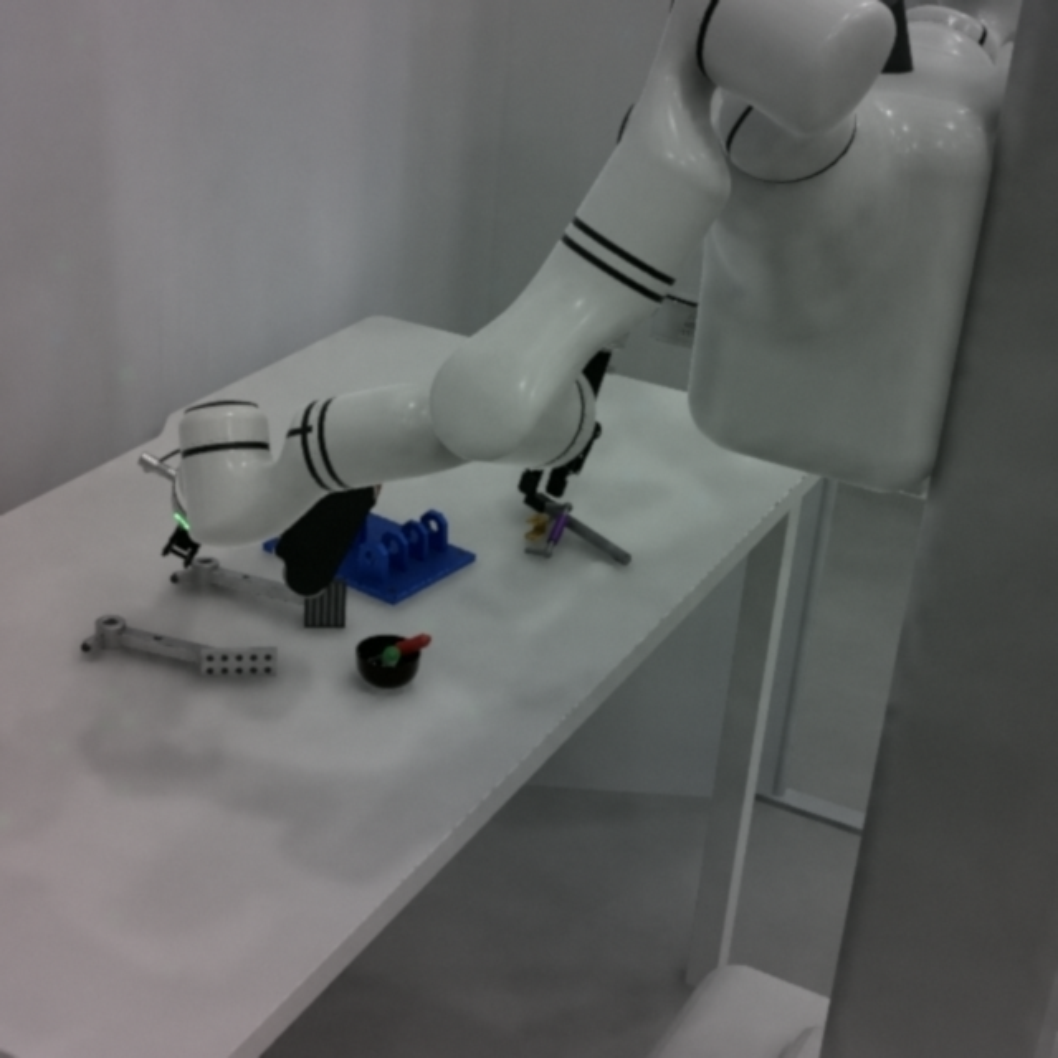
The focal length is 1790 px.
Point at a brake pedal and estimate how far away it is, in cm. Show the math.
Location: (323, 612)
Opposite edges: (170, 579), (345, 605)
Span in pixels = √((345 - 170)² + (605 - 579)²) = 177 px
True span ≈ 15.3 cm
Depth = focal length · true span / span in pixels = 1790 · 15.3 / 177 = 154.7 cm
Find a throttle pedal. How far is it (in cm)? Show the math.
Location: (225, 667)
Opposite edges: (94, 633), (277, 669)
Span in pixels = √((277 - 94)² + (669 - 633)²) = 187 px
True span ≈ 14.8 cm
Depth = focal length · true span / span in pixels = 1790 · 14.8 / 187 = 141.7 cm
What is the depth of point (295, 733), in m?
1.325
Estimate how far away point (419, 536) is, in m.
1.561
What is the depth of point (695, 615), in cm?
248.2
